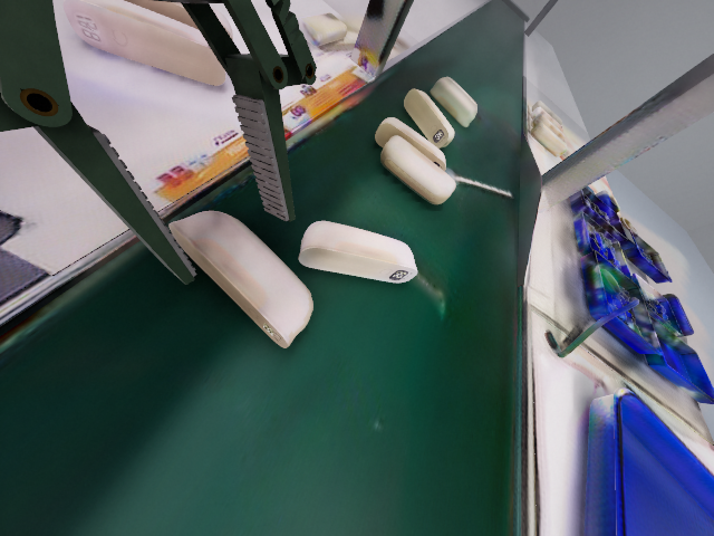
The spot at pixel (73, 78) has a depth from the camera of 7.3 inches.
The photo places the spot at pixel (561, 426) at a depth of 9.6 inches.
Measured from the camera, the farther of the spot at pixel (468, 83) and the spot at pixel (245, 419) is the spot at pixel (468, 83).
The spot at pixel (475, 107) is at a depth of 18.6 inches.
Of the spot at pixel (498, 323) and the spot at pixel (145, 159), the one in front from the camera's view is the spot at pixel (145, 159).
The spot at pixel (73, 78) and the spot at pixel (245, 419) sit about 11.6 inches from each other.
